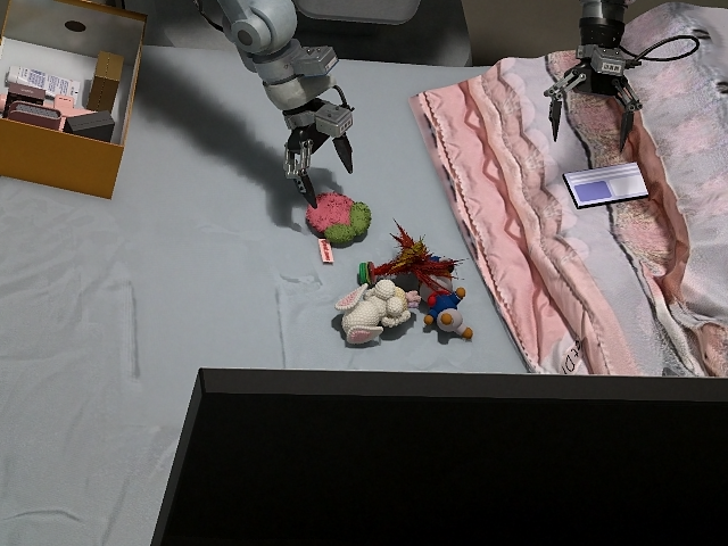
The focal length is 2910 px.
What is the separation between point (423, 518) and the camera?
8.070 feet

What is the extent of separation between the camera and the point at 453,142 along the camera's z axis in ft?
15.085

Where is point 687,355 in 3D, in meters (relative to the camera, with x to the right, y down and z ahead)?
(0.473, 0.121, 4.258)

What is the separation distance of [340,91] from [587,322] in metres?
0.503

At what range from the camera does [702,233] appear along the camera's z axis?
432.1 cm

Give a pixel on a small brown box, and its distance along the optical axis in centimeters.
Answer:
[105, 92], 445.5 centimeters

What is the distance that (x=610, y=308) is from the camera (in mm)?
4274

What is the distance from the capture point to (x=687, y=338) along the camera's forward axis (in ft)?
13.975

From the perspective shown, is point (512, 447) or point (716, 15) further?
point (716, 15)

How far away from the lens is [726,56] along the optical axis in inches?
177.03

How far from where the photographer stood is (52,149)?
14.140ft

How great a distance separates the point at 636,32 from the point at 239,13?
27.60 inches

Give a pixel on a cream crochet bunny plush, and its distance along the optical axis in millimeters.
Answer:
[375,308], 4296 millimeters

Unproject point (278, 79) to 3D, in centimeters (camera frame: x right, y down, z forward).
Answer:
(-12.7, -28.6, 430.1)

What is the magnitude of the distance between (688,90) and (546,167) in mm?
249

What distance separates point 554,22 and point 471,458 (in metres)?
3.106

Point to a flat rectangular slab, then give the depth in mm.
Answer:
(610, 178), 4490 mm

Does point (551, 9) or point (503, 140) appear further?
point (551, 9)

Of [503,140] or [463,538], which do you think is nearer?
[463,538]

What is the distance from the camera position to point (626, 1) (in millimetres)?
4268
